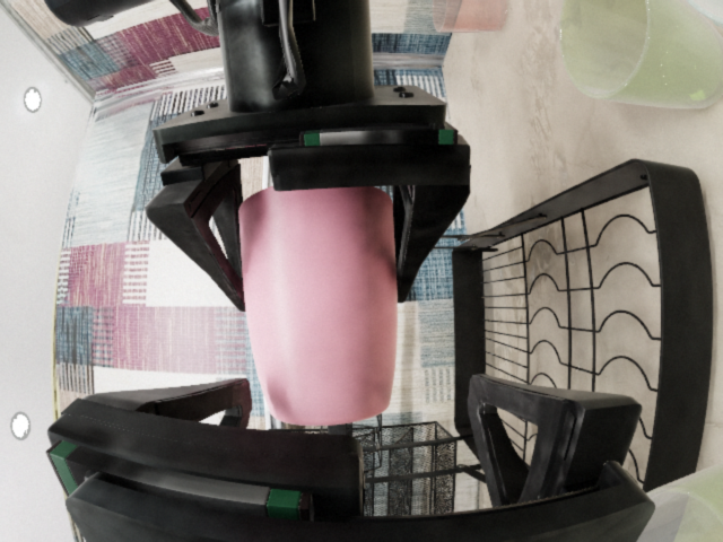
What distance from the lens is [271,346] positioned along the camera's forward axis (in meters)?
0.145

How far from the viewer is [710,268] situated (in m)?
0.136

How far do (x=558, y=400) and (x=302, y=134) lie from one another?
10.6 cm

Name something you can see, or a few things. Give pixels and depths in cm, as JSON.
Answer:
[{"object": "black wire tiered shelf", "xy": [403, 505], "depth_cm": 53.6}, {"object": "opaque pink cup", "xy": [329, 369], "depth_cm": 14.0}, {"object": "black dish rack", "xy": [686, 220], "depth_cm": 13.8}]

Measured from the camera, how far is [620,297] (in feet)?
0.826

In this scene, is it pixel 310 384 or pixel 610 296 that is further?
pixel 610 296

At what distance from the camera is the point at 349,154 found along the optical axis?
11.2 cm

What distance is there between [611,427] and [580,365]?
298mm

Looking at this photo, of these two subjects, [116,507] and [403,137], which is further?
[403,137]

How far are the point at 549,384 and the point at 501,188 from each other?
0.286 metres

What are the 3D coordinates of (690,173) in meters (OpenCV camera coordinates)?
(0.188, -0.056, 0.142)

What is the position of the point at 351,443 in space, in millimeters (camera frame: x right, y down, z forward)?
(-2, 32, 62)

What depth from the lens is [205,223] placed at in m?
0.135

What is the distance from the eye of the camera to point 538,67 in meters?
0.344

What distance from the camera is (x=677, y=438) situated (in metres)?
0.128

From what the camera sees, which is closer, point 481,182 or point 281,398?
point 281,398

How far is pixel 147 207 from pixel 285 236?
5.7cm

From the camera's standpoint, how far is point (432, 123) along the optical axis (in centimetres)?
11.0
